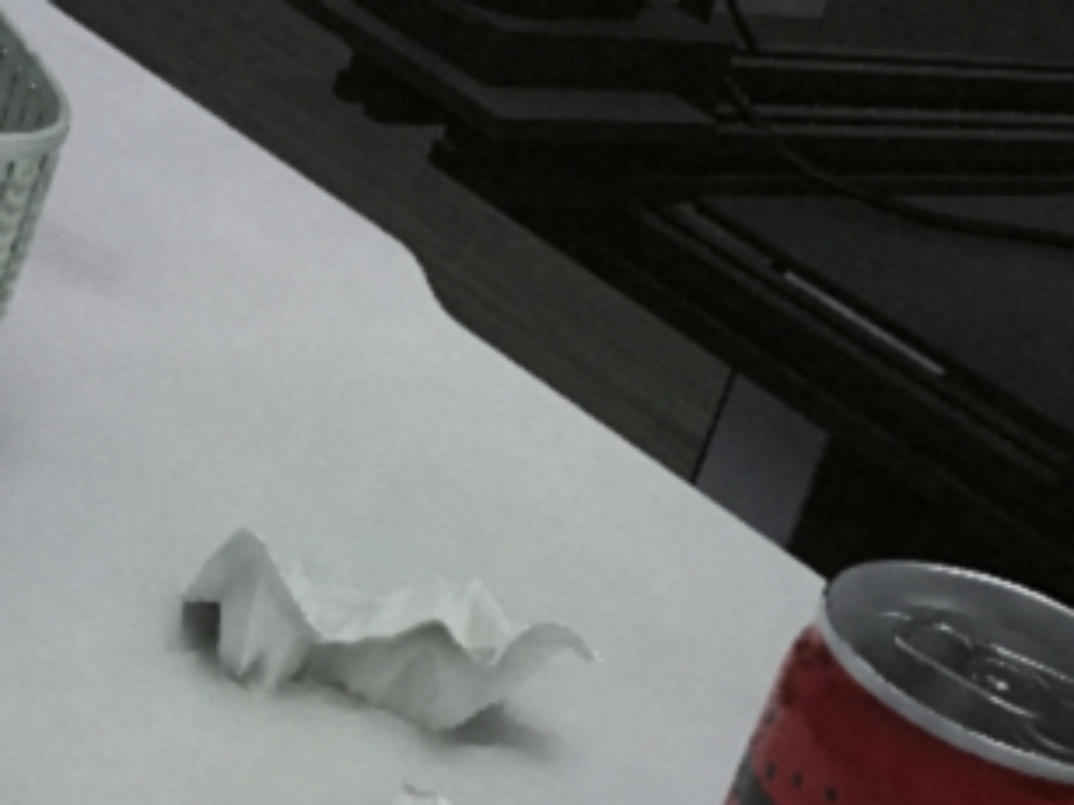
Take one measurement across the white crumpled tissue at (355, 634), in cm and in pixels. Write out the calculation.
Real size ≈ 8.0 cm
Opposite edges: (178, 596), (531, 672)
Size in the image = √((531 - 178)² + (672 - 596)²) = 361 px
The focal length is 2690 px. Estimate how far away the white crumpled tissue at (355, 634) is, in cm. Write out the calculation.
Distance from the camera = focal length × real size / size in the image = 2690 × 8.0 / 361 = 59.6 cm
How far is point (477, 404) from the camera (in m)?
0.78
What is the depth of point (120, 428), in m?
0.69
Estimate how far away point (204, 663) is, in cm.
60.0
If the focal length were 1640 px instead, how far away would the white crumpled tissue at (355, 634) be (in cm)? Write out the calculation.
Distance from the camera = focal length × real size / size in the image = 1640 × 8.0 / 361 = 36.3 cm
